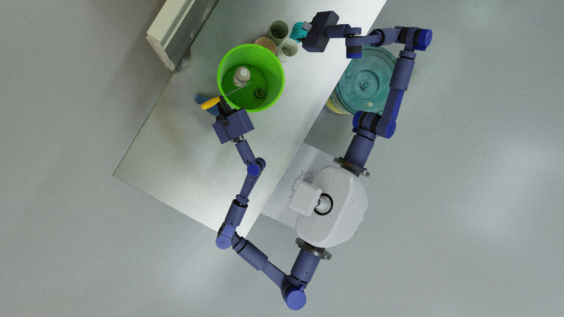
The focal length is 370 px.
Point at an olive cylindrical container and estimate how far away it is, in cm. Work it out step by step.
Pixel: (278, 27)
Edge pixels: (271, 39), (285, 22)
Apparent size = sqrt((285 - 271)**2 + (39 - 22)**2) = 22 px
True size ~ 10.2 cm
Distance = focal length * true size / apparent size = 370 * 10.2 / 22 = 171.5 cm
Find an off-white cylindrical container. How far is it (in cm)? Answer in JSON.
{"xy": [290, 49], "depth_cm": 188.4}
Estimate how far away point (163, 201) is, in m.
1.851
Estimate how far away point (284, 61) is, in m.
1.917
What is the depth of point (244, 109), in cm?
132.5
